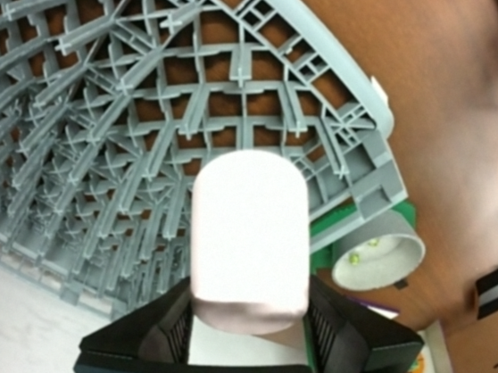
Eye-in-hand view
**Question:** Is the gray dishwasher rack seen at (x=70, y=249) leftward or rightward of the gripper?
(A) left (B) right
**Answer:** A

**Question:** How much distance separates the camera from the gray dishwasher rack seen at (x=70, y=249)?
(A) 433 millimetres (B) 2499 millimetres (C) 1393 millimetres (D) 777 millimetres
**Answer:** A

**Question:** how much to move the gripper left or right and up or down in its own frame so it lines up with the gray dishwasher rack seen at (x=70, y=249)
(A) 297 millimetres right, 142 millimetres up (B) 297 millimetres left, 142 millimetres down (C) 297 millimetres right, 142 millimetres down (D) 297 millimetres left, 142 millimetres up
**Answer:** B

